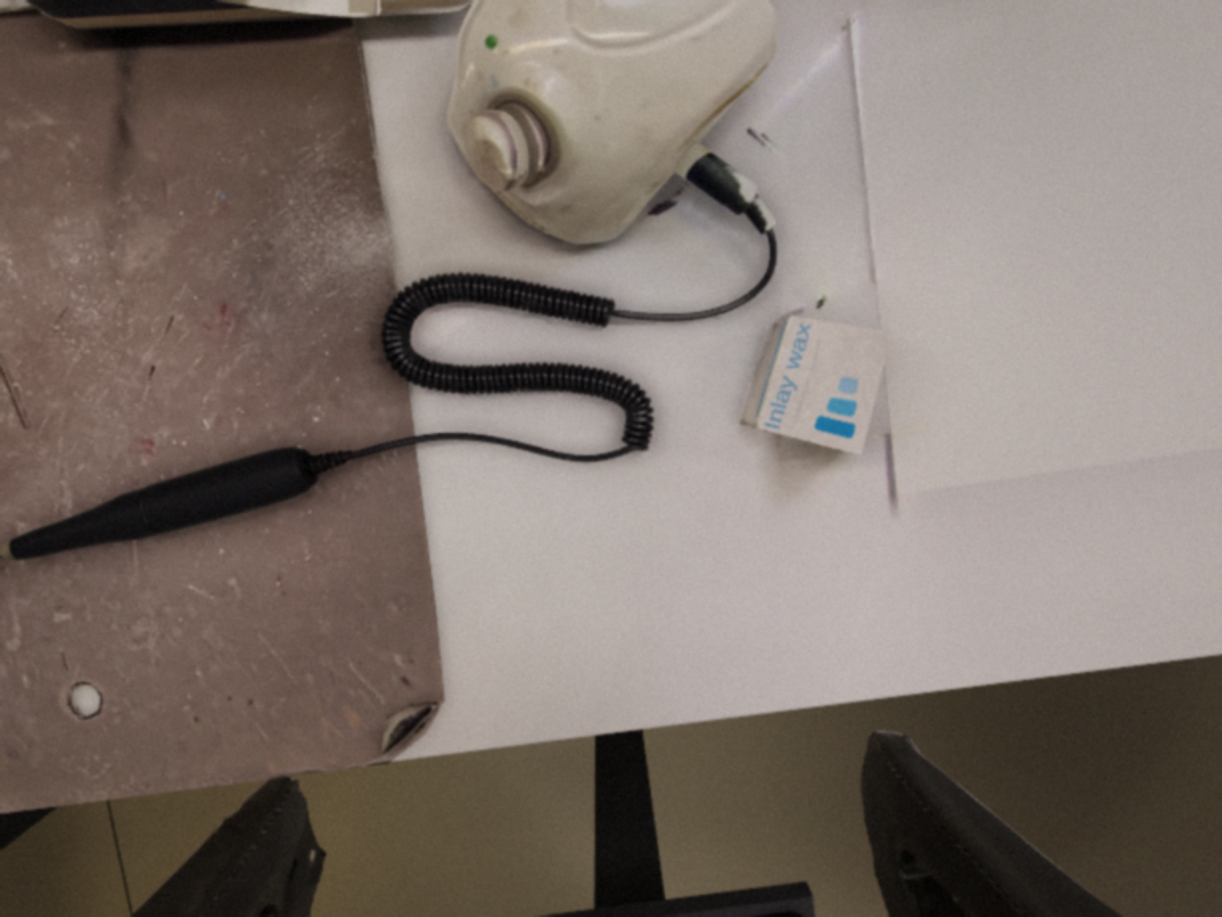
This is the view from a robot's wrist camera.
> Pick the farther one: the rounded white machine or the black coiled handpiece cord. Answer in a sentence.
Looking at the rounded white machine and the black coiled handpiece cord, the one further back is the black coiled handpiece cord.
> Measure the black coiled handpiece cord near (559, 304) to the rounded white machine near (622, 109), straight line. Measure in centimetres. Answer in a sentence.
From the black coiled handpiece cord near (559, 304) to the rounded white machine near (622, 109) it is 9.6 centimeters.
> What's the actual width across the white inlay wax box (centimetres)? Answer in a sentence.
The real-world width of the white inlay wax box is close to 6.3 centimeters.
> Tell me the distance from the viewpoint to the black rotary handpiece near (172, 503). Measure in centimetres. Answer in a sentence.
From the lens, the black rotary handpiece near (172, 503) is about 33.2 centimeters away.
